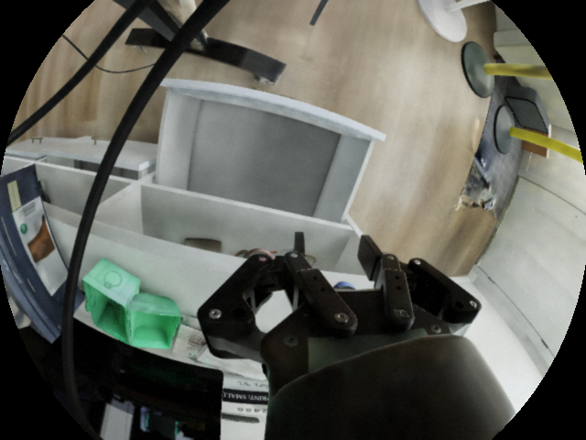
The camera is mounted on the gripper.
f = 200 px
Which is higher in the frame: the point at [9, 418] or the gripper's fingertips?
the gripper's fingertips
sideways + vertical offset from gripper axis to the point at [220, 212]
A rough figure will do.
left: 20 cm, down: 5 cm
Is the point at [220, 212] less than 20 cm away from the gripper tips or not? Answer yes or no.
no
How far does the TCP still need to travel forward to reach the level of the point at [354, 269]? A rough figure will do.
around 22 cm
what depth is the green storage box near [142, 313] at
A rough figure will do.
around 25 cm
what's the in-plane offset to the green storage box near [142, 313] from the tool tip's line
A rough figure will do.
left: 28 cm, down: 15 cm
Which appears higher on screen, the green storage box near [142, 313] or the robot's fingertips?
the robot's fingertips
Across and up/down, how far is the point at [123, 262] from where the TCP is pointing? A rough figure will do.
left: 27 cm, down: 5 cm
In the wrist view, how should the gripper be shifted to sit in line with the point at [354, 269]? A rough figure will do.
right: 10 cm, down: 17 cm
